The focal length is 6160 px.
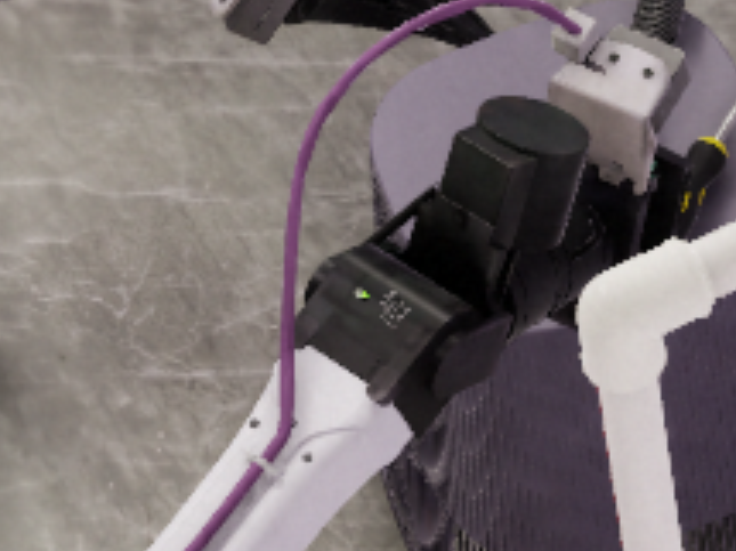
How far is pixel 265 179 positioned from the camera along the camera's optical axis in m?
3.706

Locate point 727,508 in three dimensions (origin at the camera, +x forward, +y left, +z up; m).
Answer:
(3.394, -0.198, -0.128)

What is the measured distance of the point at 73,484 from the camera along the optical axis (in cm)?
358.5

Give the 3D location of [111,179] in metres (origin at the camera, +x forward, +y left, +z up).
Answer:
(3.718, 0.155, 0.058)

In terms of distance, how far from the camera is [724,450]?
11.021 ft

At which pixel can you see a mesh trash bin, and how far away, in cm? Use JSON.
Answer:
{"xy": [511, 432], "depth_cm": 330.8}

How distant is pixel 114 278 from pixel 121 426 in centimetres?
10.9

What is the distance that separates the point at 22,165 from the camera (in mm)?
3732

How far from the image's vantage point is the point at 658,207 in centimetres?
311.0

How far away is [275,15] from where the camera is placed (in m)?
3.382

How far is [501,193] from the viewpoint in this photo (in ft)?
9.754

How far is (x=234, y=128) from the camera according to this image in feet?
12.246
